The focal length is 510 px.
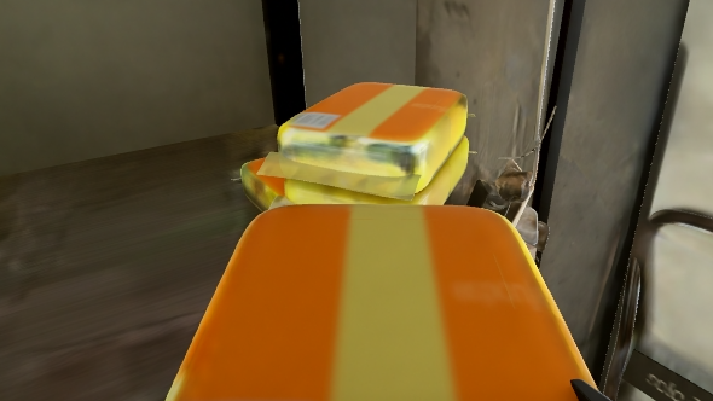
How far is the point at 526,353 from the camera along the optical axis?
0.329ft

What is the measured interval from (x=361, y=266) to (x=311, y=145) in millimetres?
129

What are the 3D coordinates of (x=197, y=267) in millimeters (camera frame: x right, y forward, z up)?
(-88, 283, -37)

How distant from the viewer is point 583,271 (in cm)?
99.5

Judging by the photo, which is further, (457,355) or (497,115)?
(497,115)

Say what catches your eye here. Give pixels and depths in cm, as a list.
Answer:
- orange yellow sponge pack [406,146]: 23.3 cm

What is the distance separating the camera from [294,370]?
0.319 feet

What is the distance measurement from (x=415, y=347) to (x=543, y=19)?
2.215ft

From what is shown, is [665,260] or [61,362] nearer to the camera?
[61,362]

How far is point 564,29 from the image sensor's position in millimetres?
692

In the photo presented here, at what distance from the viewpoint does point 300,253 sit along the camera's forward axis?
0.14m

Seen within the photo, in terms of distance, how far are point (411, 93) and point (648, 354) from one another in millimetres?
966

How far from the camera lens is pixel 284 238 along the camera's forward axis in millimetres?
142

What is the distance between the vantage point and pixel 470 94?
25.94 inches

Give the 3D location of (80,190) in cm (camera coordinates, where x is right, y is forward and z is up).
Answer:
(-20.6, 38.4, 0.7)

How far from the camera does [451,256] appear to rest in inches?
5.22

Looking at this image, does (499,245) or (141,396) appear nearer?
(499,245)

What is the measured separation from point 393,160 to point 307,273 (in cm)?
11.7
